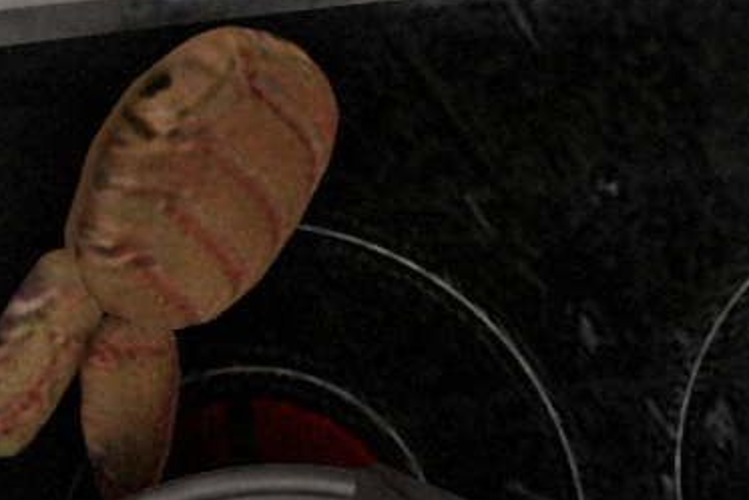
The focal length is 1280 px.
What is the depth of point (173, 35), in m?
0.204
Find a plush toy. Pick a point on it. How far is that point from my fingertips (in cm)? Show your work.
Where the fingertips would meet: pixel (89, 496), depth ≈ 13.7 cm
Plush toy: pixel (227, 183), depth ≈ 18.4 cm
Ahead = object depth - fingertip depth = 18.4 - 13.7 = 4.7 cm
Right of the fingertips ≈ 1.5 cm
Down from the fingertips ≈ -3.6 cm
Distance = √(ahead² + right² + down²) = √(4.7² + 1.5² + (-3.6)²) = 6.1 cm
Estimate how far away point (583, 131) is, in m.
0.206
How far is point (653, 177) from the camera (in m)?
0.206
